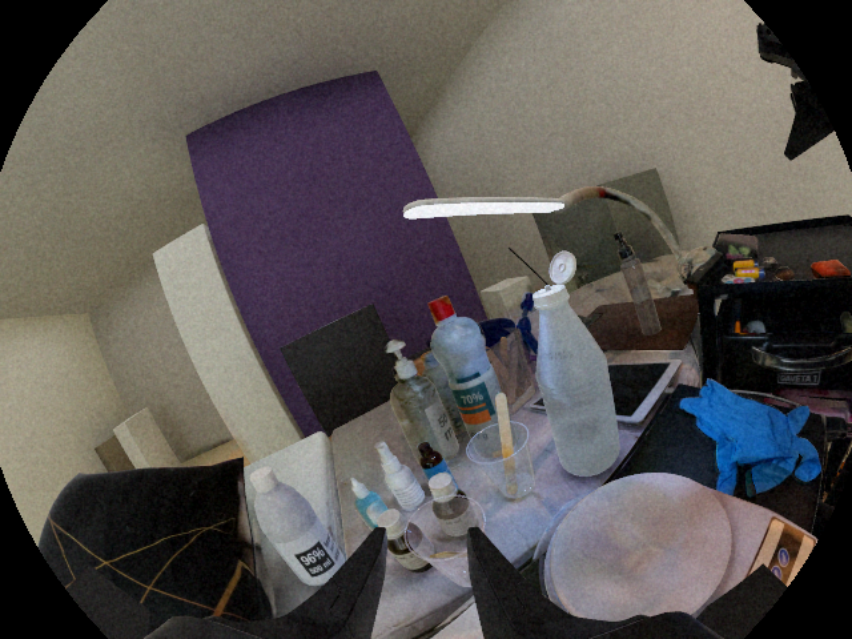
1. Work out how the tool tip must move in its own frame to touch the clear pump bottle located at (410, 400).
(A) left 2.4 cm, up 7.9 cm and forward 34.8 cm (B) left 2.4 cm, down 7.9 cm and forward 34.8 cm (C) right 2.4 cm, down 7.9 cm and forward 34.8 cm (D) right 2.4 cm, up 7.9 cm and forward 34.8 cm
(B) left 2.4 cm, down 7.9 cm and forward 34.8 cm
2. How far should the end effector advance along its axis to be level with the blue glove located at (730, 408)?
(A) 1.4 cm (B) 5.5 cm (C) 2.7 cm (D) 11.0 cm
(D) 11.0 cm
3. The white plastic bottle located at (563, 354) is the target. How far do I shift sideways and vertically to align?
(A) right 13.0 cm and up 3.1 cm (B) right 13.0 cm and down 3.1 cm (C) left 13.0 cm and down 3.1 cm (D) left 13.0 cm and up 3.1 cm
(A) right 13.0 cm and up 3.1 cm
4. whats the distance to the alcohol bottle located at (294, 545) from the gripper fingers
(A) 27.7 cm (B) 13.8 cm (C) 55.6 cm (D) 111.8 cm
(A) 27.7 cm
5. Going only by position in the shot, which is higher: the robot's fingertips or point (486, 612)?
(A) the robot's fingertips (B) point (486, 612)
(A) the robot's fingertips
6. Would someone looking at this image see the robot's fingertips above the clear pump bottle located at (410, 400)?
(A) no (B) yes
(A) no
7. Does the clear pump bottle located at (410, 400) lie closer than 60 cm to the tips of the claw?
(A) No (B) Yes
(B) Yes
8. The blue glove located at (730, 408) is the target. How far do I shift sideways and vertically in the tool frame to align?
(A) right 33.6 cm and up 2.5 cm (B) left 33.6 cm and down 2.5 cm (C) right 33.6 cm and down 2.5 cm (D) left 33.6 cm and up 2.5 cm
(C) right 33.6 cm and down 2.5 cm
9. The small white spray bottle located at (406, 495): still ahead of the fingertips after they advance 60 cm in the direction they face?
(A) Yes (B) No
(B) No
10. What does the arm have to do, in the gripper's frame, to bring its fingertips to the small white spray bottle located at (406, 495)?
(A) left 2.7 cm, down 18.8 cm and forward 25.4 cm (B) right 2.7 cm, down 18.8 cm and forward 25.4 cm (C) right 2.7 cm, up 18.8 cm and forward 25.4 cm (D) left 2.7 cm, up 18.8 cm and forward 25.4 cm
(A) left 2.7 cm, down 18.8 cm and forward 25.4 cm
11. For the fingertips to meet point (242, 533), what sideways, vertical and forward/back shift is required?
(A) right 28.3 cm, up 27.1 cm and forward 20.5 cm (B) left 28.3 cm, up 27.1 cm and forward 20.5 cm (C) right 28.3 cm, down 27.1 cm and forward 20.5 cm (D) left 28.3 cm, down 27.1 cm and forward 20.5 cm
(D) left 28.3 cm, down 27.1 cm and forward 20.5 cm
